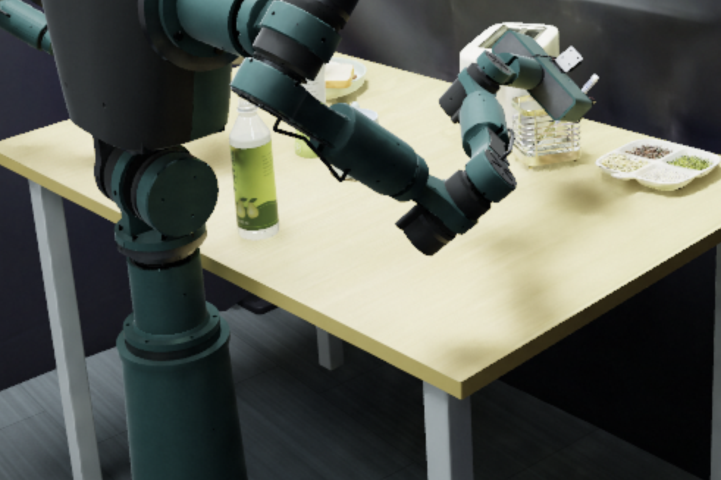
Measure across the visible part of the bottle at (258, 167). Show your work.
True span ≈ 6.2 cm
Edge pixels: (232, 170), (274, 166)
Apparent span = √((274 − 232)² + (170 − 166)²) = 42 px
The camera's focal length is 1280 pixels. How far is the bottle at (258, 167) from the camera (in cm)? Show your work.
Distance = focal length × true span / apparent span = 1280 × 6.2 / 42 = 189.0 cm
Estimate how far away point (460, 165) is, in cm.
212.3
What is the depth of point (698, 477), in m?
2.490
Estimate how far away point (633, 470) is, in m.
2.526
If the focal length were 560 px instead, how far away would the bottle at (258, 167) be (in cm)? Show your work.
Distance = focal length × true span / apparent span = 560 × 6.2 / 42 = 82.7 cm
